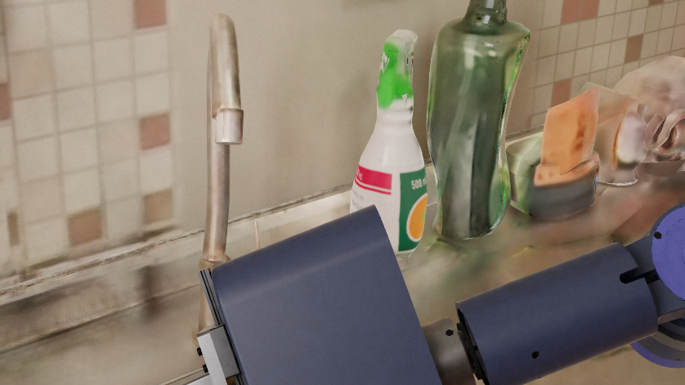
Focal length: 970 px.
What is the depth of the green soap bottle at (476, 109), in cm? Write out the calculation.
Real span ≈ 8.0 cm
Edge pixels: (427, 103), (509, 113)
Span in pixels = √((509 - 427)² + (113 - 103)²) = 83 px
Distance from the camera = focal length × real span / span in pixels = 970 × 8.0 / 83 = 93.5 cm
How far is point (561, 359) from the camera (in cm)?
44.7
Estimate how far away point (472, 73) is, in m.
0.916
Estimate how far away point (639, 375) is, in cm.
78.2
